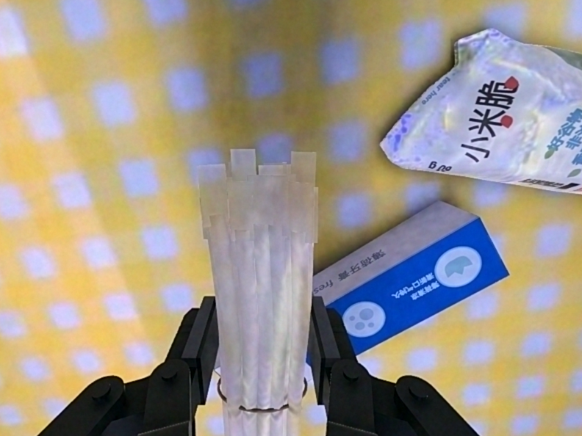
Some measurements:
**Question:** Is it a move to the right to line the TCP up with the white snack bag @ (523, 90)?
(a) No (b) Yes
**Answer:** b

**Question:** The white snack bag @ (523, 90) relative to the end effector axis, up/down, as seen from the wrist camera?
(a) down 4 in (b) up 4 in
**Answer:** b

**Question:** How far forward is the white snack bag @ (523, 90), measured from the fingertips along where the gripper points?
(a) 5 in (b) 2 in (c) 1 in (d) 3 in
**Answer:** d

